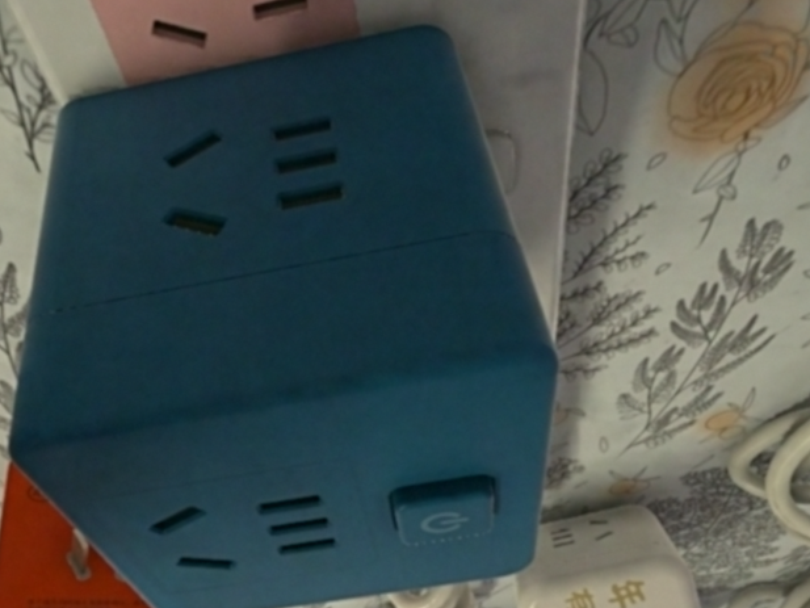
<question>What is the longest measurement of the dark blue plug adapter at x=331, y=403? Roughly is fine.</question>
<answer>8 cm.</answer>
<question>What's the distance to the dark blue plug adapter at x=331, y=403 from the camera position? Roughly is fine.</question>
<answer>8 cm or so.</answer>
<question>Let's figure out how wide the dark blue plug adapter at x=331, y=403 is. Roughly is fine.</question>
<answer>Maybe 6 cm.</answer>
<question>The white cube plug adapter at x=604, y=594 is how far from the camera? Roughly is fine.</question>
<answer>27 cm, roughly.</answer>
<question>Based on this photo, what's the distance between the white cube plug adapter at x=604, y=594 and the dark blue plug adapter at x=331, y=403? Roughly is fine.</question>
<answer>Close to 22 cm.</answer>
